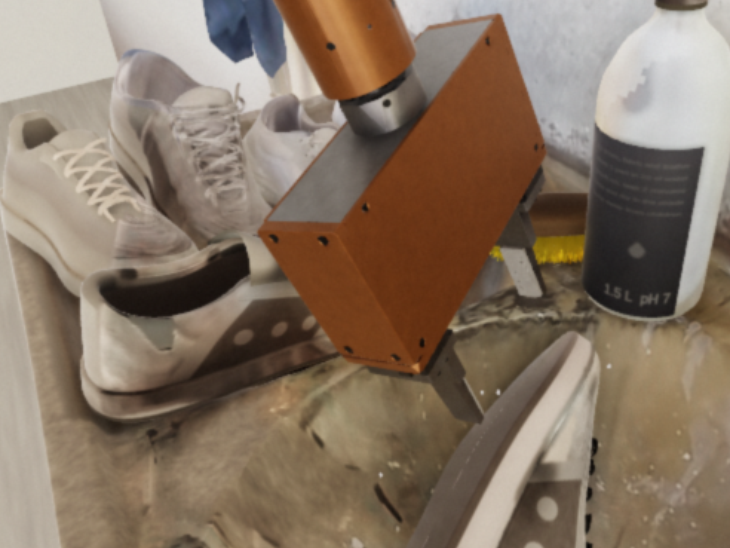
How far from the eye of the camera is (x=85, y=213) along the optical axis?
2.156 feet

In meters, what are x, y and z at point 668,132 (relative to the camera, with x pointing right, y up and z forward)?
(0.195, 0.091, 0.467)

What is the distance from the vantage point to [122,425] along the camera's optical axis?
54.8 centimetres

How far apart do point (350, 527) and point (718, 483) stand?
27.3cm

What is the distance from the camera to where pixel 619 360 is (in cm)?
57.5

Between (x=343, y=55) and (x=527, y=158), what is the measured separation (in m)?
0.13

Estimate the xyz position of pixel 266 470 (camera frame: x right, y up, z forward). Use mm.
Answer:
(-67, -132, 501)

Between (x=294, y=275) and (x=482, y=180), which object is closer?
(x=294, y=275)

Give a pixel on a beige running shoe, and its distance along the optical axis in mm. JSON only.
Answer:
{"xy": [57, 210], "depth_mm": 660}

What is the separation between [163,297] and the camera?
0.58 meters

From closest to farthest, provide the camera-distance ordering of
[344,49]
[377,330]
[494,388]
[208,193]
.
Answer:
[344,49] → [377,330] → [494,388] → [208,193]

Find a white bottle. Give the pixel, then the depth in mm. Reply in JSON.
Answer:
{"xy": [681, 119], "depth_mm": 461}

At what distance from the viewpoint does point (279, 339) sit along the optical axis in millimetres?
579

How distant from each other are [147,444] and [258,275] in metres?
0.14

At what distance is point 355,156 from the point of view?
306 mm

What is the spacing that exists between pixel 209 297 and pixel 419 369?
336 millimetres

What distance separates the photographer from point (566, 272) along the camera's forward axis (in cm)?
62.4

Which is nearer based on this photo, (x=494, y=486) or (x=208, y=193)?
(x=494, y=486)

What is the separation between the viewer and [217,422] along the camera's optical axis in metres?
0.52
